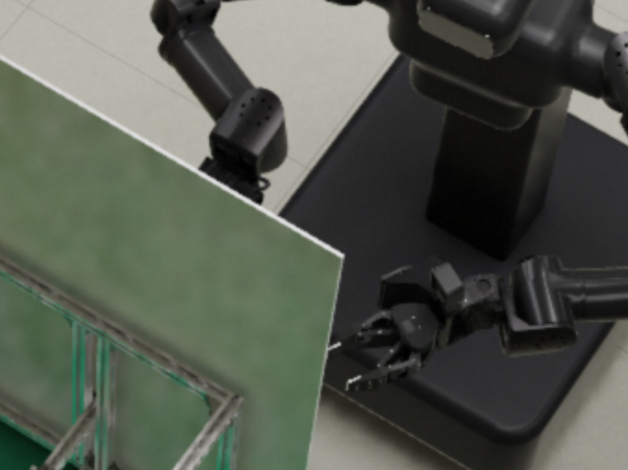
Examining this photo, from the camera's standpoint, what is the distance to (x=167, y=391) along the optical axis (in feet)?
14.508

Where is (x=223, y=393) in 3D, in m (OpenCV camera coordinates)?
(-0.116, 0.202, 4.292)

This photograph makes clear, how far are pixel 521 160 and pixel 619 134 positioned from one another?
755mm

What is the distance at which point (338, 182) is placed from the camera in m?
5.663

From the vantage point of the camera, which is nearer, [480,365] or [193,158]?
[480,365]

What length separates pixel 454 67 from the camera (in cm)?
492.3

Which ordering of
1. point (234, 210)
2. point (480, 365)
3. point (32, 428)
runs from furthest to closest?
1. point (480, 365)
2. point (32, 428)
3. point (234, 210)

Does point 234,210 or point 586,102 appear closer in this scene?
point 234,210

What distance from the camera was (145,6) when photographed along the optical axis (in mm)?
6115

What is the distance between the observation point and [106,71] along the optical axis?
6.040m

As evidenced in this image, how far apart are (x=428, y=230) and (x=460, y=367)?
0.860 feet

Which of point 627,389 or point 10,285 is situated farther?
point 627,389

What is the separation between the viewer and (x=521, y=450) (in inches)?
215.98

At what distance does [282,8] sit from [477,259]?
2.531 feet

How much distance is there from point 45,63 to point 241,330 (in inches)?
76.98

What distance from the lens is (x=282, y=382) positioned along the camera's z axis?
13.827 feet

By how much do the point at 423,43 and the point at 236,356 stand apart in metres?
0.843

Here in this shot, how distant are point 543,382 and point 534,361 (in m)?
0.040

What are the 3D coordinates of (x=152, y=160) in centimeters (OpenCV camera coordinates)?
(-19.1, -8.9, 397.7)

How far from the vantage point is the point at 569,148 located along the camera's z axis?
5.728 m

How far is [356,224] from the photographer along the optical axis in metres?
5.624

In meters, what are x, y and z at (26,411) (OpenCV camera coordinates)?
(-0.405, 0.249, 4.741)

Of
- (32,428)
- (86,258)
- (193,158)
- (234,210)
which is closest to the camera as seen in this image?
(234,210)
